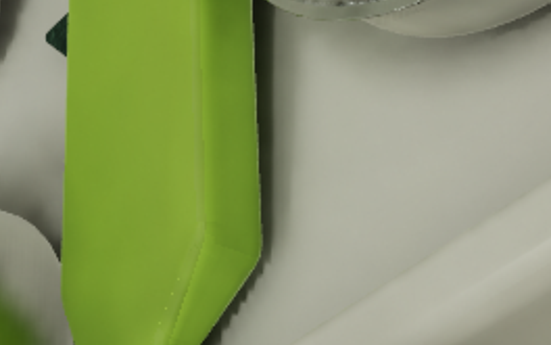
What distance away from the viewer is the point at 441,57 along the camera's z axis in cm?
21.8

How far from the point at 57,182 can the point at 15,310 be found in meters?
0.05

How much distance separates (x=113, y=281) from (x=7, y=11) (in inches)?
5.38

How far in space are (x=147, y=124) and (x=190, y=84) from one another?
0.01 m

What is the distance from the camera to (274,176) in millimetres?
242

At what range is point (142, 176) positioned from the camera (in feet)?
0.79

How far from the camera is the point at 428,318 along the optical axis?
0.533ft

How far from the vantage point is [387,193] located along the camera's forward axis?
219 mm

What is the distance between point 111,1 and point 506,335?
12.6cm

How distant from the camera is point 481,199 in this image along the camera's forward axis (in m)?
0.20

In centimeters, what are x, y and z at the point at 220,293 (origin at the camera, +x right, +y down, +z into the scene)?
(-1.1, 2.3, 23.2)

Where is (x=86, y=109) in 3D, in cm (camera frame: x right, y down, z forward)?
(-4.0, -1.3, 25.4)

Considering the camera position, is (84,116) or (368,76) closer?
(368,76)

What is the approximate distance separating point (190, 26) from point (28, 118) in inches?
4.05

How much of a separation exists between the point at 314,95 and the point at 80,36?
55 mm

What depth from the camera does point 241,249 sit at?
0.755 ft

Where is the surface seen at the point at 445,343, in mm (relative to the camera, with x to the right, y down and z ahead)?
(23, 23, 163)

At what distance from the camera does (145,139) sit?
0.789 ft

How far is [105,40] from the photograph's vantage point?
252mm
